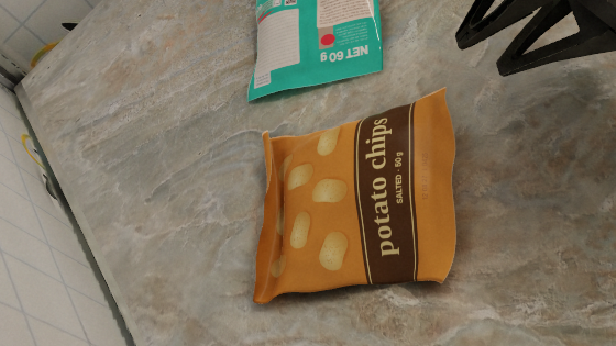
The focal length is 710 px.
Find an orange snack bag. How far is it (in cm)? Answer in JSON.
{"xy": [395, 211], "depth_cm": 52.4}
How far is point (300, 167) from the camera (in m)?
0.58
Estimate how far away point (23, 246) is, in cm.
66.0
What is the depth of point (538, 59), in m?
0.46
